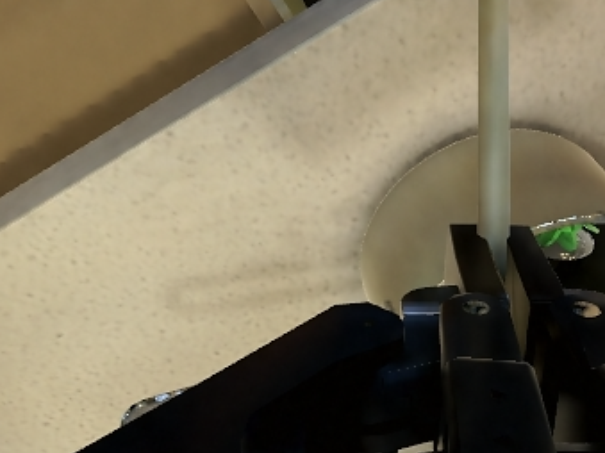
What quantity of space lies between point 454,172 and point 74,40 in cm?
29.2

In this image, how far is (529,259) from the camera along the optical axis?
0.14 metres

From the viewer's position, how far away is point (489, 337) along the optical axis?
0.11 meters

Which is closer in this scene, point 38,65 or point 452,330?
point 452,330

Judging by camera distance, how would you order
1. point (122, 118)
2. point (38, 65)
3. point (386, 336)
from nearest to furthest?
point (386, 336) → point (38, 65) → point (122, 118)

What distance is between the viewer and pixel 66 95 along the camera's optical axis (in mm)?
550

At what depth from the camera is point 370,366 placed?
0.11m

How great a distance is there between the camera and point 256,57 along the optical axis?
392 mm

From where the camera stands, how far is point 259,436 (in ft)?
0.32

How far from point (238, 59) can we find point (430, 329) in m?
0.30

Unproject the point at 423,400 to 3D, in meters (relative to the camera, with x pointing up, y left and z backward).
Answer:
(-0.028, -0.019, -0.118)

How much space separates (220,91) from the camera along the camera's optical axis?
0.39 meters

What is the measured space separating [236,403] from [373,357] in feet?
0.08

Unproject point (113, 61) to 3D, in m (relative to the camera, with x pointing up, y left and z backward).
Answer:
(0.118, 0.134, -0.541)

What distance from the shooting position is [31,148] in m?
0.57

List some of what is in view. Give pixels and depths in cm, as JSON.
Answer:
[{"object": "thin beige stick", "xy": [493, 97], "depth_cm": 15.4}]

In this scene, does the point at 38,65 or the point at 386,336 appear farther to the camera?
the point at 38,65

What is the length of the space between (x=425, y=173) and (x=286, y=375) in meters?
0.31
